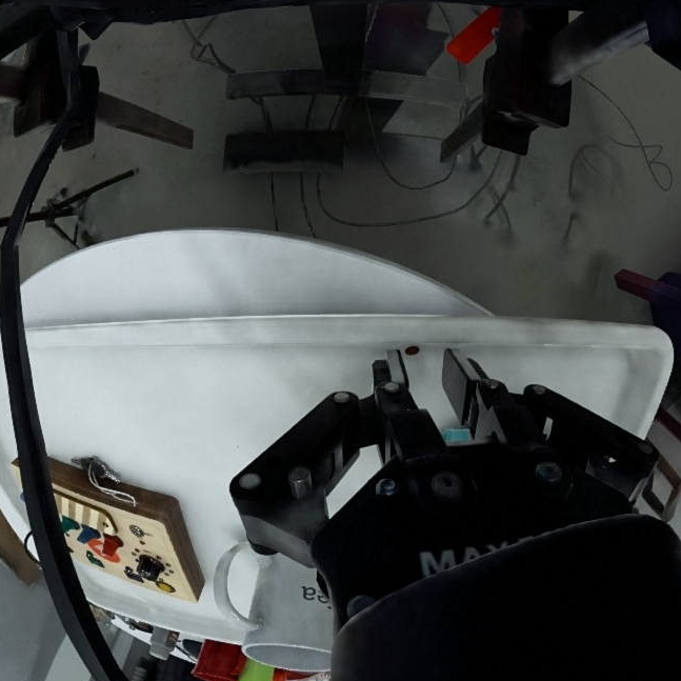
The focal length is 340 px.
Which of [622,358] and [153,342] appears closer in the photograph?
[153,342]

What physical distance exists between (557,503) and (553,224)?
1.015 metres

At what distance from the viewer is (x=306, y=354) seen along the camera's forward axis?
0.191m

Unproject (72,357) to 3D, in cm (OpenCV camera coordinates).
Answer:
(-19.6, 0.9, 19.8)

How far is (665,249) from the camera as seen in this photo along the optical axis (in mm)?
799

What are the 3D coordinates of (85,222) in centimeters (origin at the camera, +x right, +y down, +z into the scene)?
(-82.1, -39.2, 85.6)

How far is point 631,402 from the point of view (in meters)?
0.184

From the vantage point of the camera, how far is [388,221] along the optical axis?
33.51 inches

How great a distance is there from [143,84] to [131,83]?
0.053 m

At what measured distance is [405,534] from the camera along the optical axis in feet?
0.212

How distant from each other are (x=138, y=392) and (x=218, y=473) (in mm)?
82

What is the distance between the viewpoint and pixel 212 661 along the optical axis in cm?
31.0

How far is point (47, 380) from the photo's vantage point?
0.679 feet

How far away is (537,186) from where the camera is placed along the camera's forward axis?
786mm

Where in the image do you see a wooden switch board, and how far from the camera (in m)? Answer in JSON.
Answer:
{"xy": [88, 501], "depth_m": 0.213}

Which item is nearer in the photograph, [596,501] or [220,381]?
[596,501]

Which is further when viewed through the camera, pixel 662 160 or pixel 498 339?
pixel 662 160

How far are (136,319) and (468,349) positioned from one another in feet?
0.666
